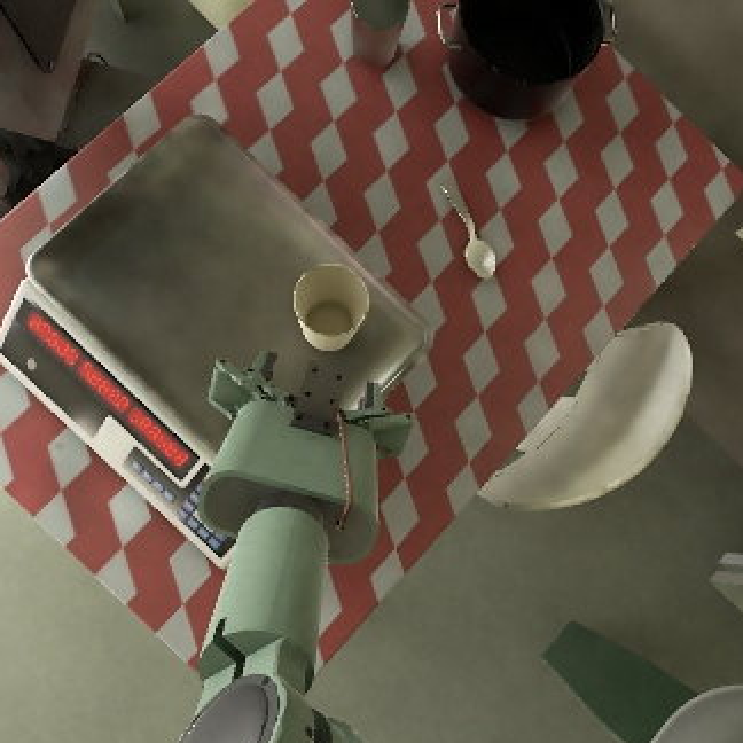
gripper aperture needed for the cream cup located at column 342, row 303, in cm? Just about 6.9 cm.
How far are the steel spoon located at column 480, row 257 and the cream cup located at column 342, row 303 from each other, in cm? My estimate is 22.5 cm.
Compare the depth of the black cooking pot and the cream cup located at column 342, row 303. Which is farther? The black cooking pot is deeper.
